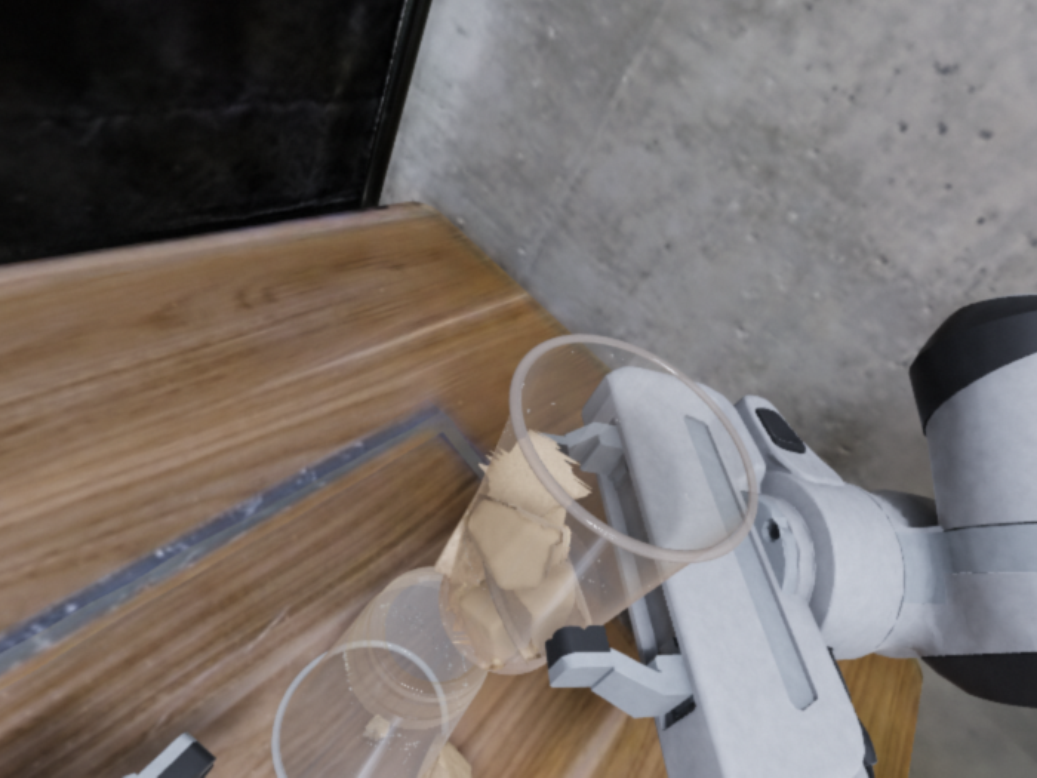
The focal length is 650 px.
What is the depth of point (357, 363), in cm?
54.9
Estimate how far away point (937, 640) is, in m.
0.296
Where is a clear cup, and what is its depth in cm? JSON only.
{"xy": [596, 569], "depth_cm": 19.9}
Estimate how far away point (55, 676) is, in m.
0.315
